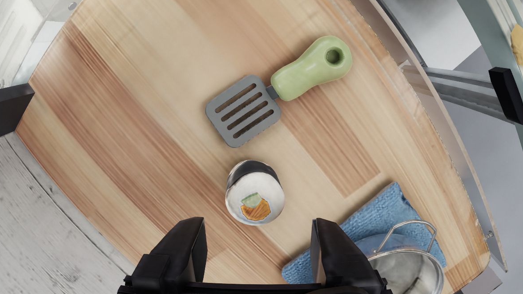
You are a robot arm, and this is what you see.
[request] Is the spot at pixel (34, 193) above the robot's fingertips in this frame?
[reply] yes
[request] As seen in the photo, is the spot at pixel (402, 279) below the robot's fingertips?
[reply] yes
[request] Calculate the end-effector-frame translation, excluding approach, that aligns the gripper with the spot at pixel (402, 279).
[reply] 115 mm right, 81 mm down
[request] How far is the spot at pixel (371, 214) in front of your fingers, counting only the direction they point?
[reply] 46 mm
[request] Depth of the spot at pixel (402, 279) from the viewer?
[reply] 207 mm
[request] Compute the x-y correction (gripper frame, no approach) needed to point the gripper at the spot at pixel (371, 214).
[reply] 74 mm right, 17 mm down
